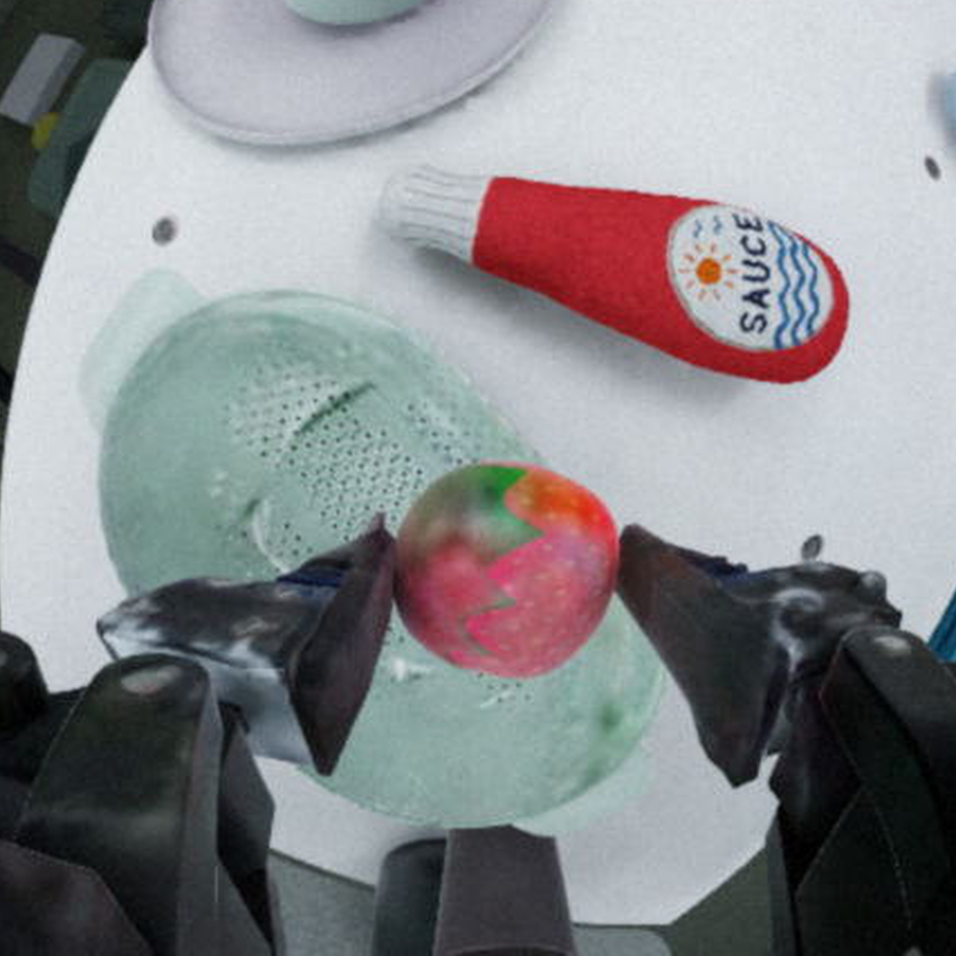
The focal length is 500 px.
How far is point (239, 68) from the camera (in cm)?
22.7
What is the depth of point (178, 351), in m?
0.177
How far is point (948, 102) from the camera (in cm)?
21.5
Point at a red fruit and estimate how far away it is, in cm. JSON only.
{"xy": [474, 607], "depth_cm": 8.3}
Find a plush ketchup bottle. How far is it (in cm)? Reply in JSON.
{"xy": [752, 281], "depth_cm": 17.5}
